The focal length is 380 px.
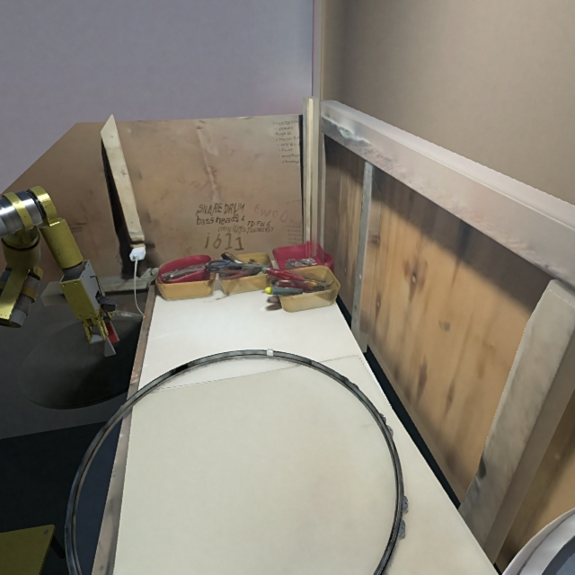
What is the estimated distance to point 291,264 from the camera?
4.472 ft

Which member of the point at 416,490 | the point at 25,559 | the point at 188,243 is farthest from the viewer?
the point at 188,243

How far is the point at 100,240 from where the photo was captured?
130.7cm

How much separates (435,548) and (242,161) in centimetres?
112.9

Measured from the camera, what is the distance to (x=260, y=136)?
1236 millimetres

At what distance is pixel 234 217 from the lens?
1.362 meters

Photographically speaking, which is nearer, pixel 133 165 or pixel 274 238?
pixel 133 165

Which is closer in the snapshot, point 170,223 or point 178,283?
point 178,283

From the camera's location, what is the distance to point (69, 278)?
2.513ft

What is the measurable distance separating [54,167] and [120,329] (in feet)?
1.923

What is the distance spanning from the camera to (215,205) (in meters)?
1.324

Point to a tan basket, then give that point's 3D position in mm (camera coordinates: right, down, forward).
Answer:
(199, 289), at (-278, 7, 1211)

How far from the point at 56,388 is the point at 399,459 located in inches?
40.40

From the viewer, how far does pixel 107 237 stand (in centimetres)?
130.7

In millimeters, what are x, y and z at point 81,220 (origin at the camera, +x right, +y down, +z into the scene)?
(-681, -221, 1261)

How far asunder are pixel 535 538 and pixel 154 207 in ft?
4.251

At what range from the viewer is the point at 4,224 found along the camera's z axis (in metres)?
0.649

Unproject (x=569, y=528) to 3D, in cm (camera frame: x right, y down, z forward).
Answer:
(13.7, 11.8, 18.6)
